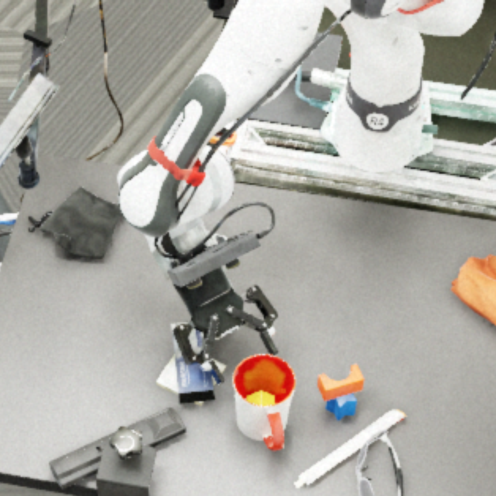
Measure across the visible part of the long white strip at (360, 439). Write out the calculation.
Actual size ~ 20.1 cm
Endpoints: (293, 486), (401, 412)
Size in pixels = sqrt((401 - 293)**2 + (486 - 412)**2) = 131 px
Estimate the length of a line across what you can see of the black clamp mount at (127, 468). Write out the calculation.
Actual size ~ 7.6 cm
Endpoints: (99, 466), (152, 471)
Size in pixels = sqrt((152 - 99)**2 + (471 - 466)**2) = 53 px
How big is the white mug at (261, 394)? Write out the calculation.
Actual size ~ 12.9 cm
Endpoints: (253, 438), (269, 354)
Size in pixels = sqrt((269 - 253)**2 + (438 - 354)**2) = 86 px
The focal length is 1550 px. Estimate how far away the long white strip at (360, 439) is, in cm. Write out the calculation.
Distance = focal length * actual size / size in pixels = 1550 * 20.1 / 131 = 237.8 cm
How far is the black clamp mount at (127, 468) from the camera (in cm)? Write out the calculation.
Distance = focal length * actual size / size in pixels = 1550 * 7.6 / 53 = 222.3 cm
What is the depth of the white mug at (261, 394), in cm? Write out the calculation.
Distance = focal length * actual size / size in pixels = 1550 * 12.9 / 86 = 232.5 cm
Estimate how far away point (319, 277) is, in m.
2.425
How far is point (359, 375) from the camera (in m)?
2.244
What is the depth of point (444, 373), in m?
2.327
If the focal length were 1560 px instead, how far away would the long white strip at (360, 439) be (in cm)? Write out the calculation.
Distance = focal length * actual size / size in pixels = 1560 * 20.1 / 131 = 239.4 cm
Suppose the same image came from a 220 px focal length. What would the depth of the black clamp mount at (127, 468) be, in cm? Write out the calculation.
Distance = focal length * actual size / size in pixels = 220 * 7.6 / 53 = 31.5 cm
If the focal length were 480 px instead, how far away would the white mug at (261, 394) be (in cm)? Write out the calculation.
Distance = focal length * actual size / size in pixels = 480 * 12.9 / 86 = 72.0 cm
